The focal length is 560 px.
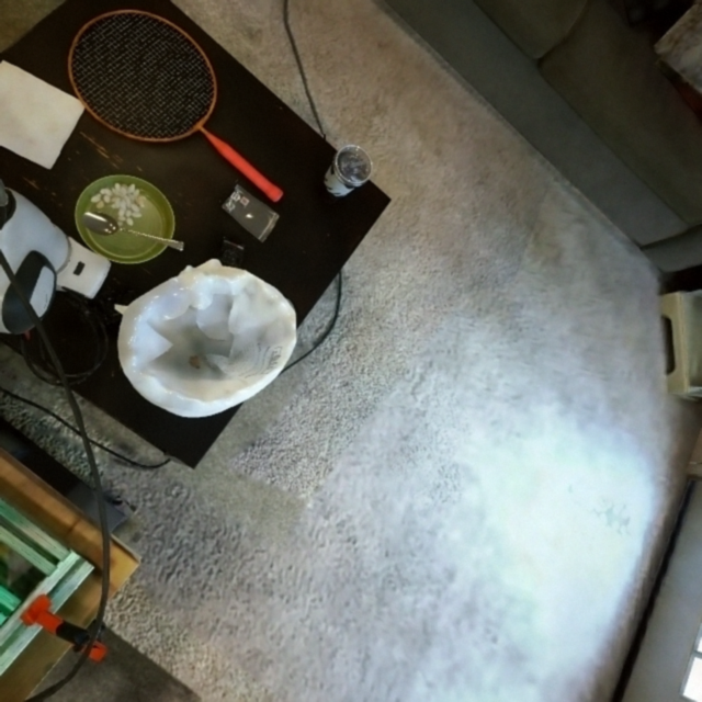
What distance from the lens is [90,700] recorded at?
1331 millimetres

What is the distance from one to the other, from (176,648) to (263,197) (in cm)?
113.8

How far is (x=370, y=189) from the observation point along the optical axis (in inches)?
54.22

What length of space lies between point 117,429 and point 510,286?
1369 millimetres

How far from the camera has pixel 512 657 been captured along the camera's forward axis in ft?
5.83

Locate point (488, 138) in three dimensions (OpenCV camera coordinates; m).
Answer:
(0.509, -0.785, 2.067)

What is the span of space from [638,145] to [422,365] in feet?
3.36

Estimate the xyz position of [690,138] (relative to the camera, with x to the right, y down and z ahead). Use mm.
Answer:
(1149, -718, 1890)

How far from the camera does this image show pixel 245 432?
1.56 meters

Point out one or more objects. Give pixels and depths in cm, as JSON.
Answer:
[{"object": "green plate", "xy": [122, 249], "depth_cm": 112.9}, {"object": "white napkin", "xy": [23, 122], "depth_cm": 109.3}, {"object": "small clear bag", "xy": [247, 216], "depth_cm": 122.8}, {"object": "cup", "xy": [331, 191], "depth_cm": 125.5}, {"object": "bin liner", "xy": [180, 348], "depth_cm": 107.4}, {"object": "silver spoon", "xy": [92, 222], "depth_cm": 110.7}]

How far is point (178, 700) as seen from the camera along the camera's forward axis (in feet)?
4.59

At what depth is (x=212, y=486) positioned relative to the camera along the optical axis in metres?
1.51

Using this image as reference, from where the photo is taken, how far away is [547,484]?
6.329 feet

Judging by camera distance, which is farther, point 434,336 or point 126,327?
point 434,336

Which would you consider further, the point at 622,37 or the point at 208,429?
the point at 622,37

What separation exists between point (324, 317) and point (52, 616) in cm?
113.8

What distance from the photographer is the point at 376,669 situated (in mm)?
1601
